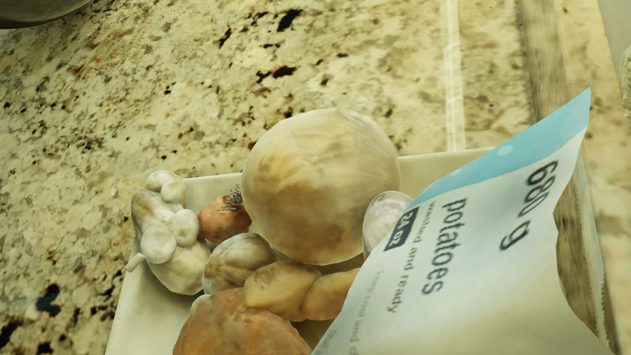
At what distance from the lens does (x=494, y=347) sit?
0.470 ft

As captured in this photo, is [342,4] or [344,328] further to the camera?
[342,4]

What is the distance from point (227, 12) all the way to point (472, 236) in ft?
1.33

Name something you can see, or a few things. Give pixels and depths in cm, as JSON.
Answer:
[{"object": "onion", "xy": [297, 197], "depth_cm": 25.7}]

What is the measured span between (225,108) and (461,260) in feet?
1.02

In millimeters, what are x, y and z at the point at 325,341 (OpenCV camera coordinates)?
(3, 60, 181)

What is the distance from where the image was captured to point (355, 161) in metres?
0.26

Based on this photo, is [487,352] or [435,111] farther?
[435,111]

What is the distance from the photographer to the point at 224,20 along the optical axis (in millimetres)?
499

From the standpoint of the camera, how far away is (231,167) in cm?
40.2

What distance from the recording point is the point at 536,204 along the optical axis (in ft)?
0.53

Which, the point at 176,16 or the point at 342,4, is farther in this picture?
the point at 176,16

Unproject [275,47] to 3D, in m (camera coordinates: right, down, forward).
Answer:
(-0.037, -0.120, 0.458)

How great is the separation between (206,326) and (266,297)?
36 mm

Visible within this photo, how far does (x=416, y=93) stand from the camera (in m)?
0.39

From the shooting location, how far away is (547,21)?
0.942 ft

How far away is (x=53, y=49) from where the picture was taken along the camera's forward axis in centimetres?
55.5

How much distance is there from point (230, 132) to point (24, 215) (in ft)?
0.66
